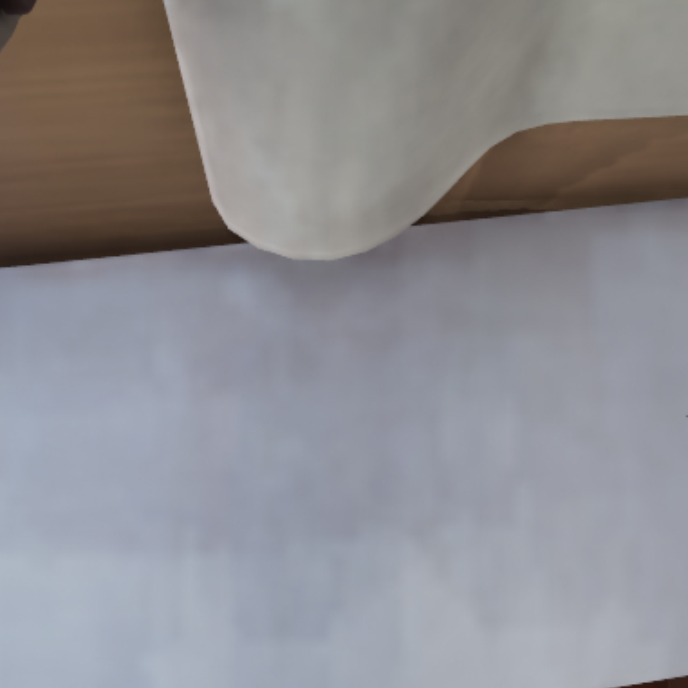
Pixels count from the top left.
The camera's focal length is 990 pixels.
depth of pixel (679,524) 0.298 metres
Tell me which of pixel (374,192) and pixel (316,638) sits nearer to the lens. pixel (374,192)
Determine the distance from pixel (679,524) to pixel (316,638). 0.113 metres
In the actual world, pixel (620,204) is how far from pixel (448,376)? 0.086 metres
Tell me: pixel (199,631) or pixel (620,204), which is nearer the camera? pixel (199,631)
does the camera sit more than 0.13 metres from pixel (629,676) yes
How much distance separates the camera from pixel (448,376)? 0.309 metres
